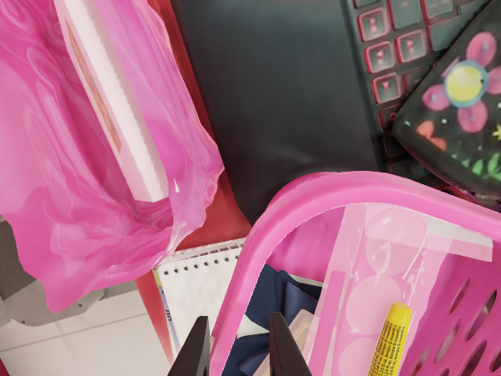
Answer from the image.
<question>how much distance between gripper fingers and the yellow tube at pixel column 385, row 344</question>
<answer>0.146 m</answer>
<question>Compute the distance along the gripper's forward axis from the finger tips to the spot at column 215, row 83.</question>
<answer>0.179 m</answer>
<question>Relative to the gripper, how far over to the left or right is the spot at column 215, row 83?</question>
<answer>0.016 m to the left</answer>
